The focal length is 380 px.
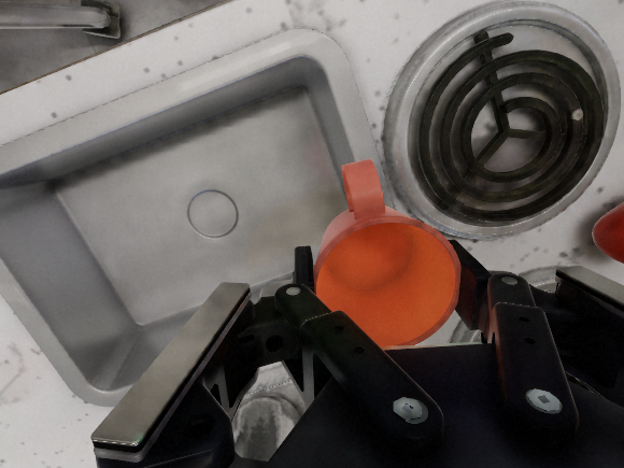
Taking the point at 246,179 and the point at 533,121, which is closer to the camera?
the point at 533,121

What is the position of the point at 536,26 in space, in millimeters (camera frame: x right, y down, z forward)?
(119, -110, 200)

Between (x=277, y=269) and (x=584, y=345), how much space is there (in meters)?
0.234

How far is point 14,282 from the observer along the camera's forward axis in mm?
241

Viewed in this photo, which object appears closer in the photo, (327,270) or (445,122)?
(327,270)

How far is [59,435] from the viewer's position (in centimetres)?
28.9

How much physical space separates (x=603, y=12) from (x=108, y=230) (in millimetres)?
356

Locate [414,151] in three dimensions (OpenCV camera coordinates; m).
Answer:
(0.060, -0.048, 0.221)

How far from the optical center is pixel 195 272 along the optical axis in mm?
319

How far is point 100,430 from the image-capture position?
6.8 centimetres

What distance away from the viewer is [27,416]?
28.2 centimetres

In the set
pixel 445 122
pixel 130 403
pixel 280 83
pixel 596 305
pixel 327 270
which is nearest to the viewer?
pixel 130 403

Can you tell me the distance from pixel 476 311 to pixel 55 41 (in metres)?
0.863

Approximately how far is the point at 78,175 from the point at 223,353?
10.03 inches

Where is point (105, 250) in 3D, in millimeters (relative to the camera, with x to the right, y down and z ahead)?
(-167, 13, 309)

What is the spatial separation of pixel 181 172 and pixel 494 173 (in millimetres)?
217

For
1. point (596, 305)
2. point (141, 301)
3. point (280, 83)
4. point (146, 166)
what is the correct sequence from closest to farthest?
point (596, 305) < point (280, 83) < point (146, 166) < point (141, 301)

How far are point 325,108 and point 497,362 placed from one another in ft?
0.626

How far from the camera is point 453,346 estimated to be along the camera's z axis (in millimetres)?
96

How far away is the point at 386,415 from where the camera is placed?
0.230 ft

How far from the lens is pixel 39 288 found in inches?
10.02

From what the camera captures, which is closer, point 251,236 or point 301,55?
point 301,55

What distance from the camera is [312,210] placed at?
0.304m
